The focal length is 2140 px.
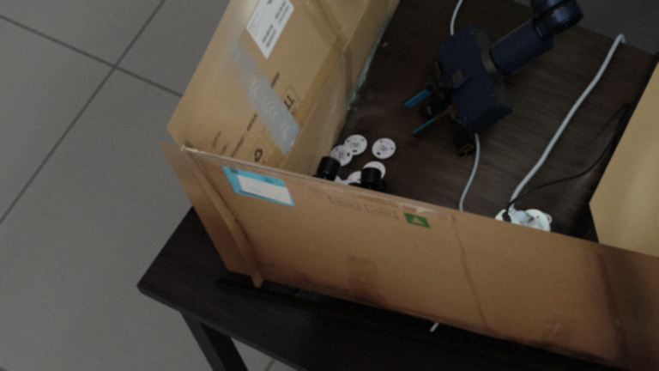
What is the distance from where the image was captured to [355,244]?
3.19 meters

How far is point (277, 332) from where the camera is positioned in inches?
134.05

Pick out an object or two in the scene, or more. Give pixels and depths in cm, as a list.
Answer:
- white cord [602,69]: 352.4 cm
- cardboard [530,264]: 303.0 cm

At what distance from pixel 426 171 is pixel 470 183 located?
0.358ft

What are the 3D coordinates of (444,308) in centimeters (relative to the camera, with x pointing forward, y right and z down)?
(328.3, 17.6, 18.9)

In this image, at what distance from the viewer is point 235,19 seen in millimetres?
3174

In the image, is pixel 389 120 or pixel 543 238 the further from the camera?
pixel 389 120

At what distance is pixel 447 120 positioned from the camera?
344.9 cm

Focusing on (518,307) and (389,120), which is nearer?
(518,307)

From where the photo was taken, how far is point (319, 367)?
11.014ft

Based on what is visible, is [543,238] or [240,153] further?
[240,153]

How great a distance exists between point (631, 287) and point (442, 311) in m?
0.41

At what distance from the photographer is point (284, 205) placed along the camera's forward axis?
316.3 centimetres

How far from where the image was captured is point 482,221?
2966 millimetres

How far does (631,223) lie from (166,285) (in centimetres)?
84.4

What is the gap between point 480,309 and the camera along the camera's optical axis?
3.23m

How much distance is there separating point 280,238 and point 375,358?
25.0cm

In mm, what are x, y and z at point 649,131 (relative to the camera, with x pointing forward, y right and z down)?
(2973, 444, -74)
